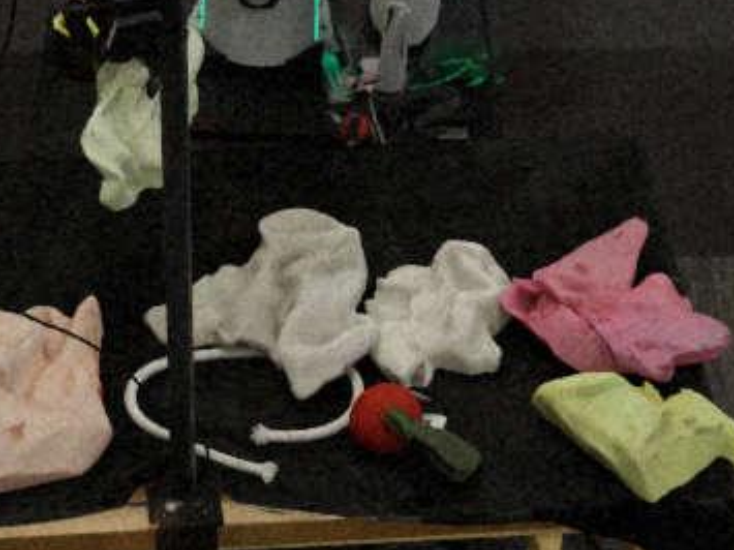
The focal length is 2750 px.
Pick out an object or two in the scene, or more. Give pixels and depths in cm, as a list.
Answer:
- white towel (460, 286): 311.6 cm
- red plush toy (393, 408): 295.6 cm
- yellow towel (693, 426): 298.3 cm

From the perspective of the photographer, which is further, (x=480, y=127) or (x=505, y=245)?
(x=480, y=127)

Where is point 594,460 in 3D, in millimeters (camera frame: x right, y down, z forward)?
(248, 202, 3000)

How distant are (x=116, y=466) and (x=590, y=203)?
2.289 feet

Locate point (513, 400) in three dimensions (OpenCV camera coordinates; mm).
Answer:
(164, 139, 3062)

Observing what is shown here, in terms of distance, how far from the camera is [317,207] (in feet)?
10.757

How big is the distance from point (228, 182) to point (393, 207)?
0.663ft

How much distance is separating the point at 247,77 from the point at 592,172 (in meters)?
0.496

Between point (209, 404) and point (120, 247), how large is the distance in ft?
0.901

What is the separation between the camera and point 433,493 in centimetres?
295.5

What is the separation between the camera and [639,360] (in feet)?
10.035

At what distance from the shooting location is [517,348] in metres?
3.119

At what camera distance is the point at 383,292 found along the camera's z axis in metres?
3.152

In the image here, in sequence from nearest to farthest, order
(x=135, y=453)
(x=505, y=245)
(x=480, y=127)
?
(x=135, y=453) < (x=505, y=245) < (x=480, y=127)

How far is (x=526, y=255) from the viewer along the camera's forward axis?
3231 millimetres

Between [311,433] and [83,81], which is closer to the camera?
[311,433]

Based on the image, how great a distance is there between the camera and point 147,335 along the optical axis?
3111 mm

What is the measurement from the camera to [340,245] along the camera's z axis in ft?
10.263
